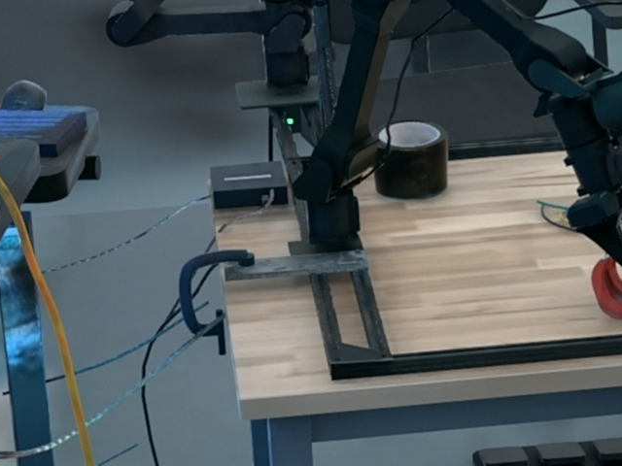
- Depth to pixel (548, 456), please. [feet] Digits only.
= 14.8
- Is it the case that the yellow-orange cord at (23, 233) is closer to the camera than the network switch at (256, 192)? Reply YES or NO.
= YES
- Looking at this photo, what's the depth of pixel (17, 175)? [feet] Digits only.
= 10.8
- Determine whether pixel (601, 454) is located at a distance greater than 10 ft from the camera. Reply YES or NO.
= YES
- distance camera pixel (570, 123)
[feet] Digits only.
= 10.3
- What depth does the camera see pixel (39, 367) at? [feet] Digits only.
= 11.4
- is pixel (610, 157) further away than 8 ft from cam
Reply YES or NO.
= YES
